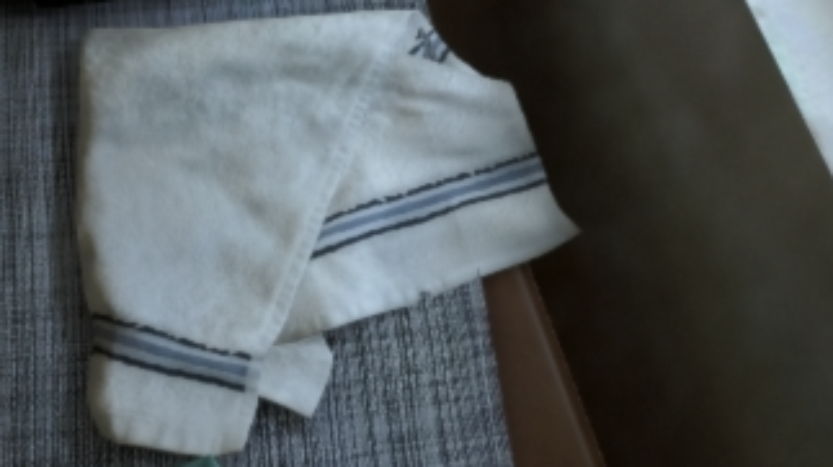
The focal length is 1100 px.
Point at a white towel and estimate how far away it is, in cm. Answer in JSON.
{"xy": [300, 210], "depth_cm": 48.0}
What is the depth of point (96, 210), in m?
0.463
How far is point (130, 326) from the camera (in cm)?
44.5
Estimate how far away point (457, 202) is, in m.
0.495
